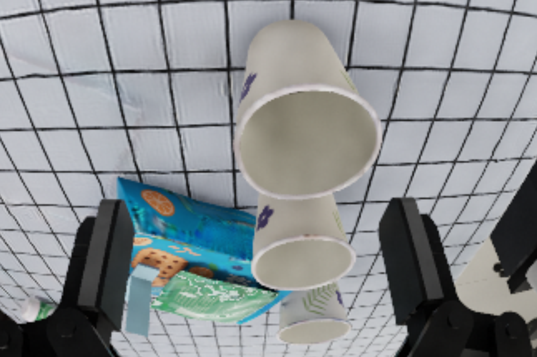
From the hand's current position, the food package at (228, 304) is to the left.
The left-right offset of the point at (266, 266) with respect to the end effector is 1.5 centimeters to the right.
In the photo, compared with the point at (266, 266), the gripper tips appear higher.
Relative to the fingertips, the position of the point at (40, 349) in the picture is lower.
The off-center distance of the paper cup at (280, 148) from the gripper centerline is 1.7 centimeters to the right.
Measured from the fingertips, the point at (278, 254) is 18.0 centimeters away.
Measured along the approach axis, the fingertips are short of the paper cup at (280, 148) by 7.7 centimeters.
